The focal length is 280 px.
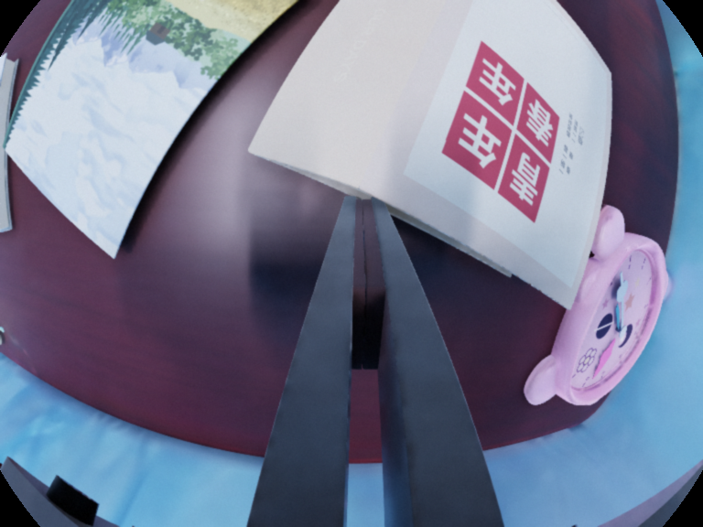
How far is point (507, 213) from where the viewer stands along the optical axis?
0.093 metres

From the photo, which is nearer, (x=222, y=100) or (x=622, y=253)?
(x=222, y=100)

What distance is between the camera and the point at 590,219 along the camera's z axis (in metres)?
0.112

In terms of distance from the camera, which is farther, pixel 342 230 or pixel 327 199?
pixel 327 199

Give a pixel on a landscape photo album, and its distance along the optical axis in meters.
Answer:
(135, 92), 0.089 meters

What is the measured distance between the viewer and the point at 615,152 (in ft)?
0.448

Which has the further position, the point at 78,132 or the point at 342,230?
the point at 78,132

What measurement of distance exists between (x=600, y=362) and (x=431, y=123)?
0.895ft

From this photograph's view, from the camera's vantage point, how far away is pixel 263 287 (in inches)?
5.66

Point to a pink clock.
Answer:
[620, 291]

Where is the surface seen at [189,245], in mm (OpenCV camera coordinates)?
(-87, -10, 133)

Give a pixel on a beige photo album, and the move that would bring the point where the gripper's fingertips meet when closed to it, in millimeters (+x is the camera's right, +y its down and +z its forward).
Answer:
(462,161), offset (33, -21, -11)

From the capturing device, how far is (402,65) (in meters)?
0.075

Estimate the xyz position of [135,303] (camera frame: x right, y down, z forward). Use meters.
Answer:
(-0.136, 0.025, 0.139)

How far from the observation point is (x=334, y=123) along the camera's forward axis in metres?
0.082

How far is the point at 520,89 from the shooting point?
0.282 ft

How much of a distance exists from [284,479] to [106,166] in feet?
0.525

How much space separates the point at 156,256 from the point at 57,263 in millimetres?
105

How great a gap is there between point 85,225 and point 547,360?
0.330 m

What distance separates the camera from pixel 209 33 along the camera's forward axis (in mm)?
87
